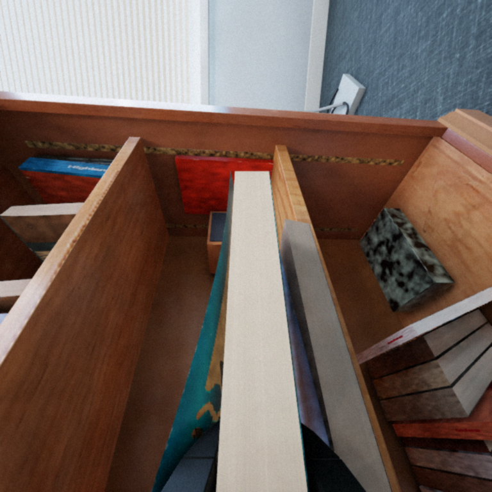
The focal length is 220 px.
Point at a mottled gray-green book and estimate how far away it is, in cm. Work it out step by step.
Location: (405, 264)
Edges: (370, 226), (427, 301)
Span in the image = √((427 - 370)² + (301 - 226)²) = 94 px
Actual span ≈ 22.4 cm
Distance = focal length × actual span / span in the image = 220 × 22.4 / 94 = 52.4 cm
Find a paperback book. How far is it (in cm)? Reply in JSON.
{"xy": [236, 346], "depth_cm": 9.5}
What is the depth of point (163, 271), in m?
0.602
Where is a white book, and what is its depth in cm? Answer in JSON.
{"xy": [393, 341], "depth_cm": 32.3}
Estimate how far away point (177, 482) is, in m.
0.070
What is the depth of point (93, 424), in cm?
30.8
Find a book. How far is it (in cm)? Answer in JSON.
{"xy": [480, 462], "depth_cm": 28.0}
